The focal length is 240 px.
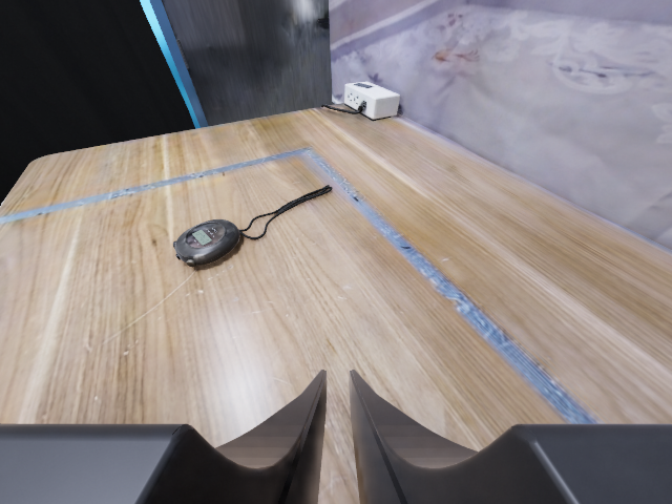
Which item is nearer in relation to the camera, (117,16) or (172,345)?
(172,345)

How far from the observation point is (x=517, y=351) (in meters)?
0.205

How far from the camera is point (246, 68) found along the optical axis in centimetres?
146.7

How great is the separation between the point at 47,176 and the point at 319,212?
47.4 cm

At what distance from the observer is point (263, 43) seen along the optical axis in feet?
4.686

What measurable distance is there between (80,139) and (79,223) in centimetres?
151.1

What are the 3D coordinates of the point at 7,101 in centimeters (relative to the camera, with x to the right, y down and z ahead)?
(-149.1, -68.5, 109.0)

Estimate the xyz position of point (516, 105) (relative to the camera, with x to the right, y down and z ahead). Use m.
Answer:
(0.273, -0.222, 0.363)

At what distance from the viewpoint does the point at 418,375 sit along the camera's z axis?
0.193 m

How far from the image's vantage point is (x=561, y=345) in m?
0.208

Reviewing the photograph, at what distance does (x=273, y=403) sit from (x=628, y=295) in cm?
35.4

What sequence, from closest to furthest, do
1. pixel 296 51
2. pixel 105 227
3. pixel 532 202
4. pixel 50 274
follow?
pixel 50 274, pixel 105 227, pixel 532 202, pixel 296 51

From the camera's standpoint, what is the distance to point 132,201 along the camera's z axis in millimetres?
356

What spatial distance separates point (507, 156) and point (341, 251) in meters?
0.343

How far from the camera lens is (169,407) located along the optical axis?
7.05 inches

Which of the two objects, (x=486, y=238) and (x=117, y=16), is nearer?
(x=486, y=238)

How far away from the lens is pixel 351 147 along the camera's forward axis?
1.548ft
